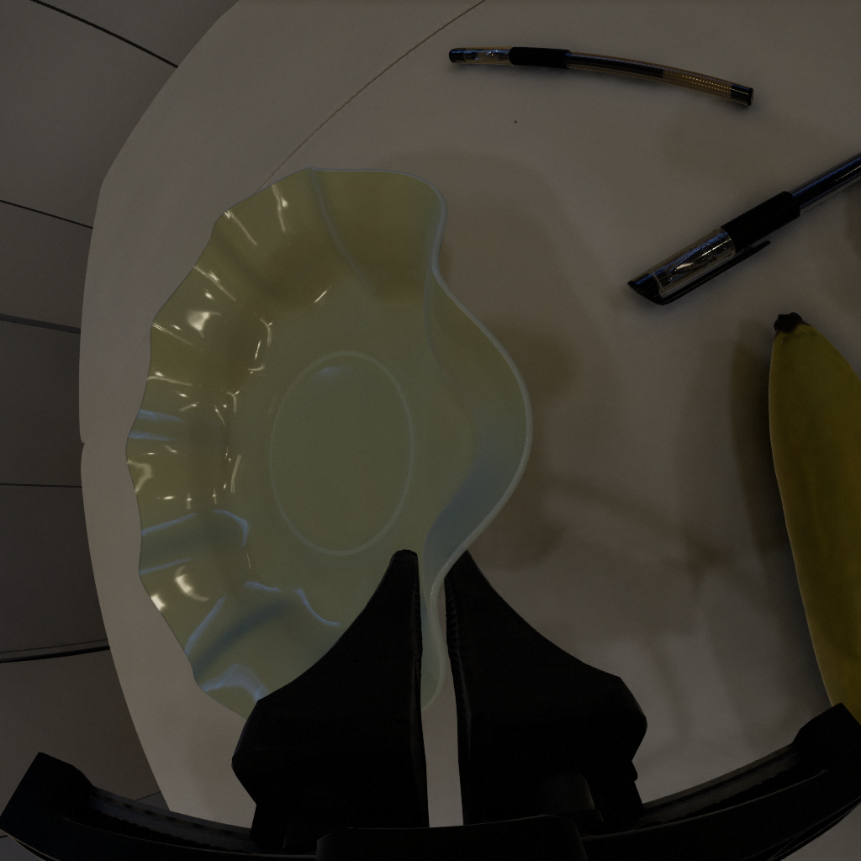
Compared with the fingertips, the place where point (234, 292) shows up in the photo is higher.
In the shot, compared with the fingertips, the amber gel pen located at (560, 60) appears higher.
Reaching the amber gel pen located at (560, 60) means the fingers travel 60 mm right, 185 mm up and 84 mm forward.
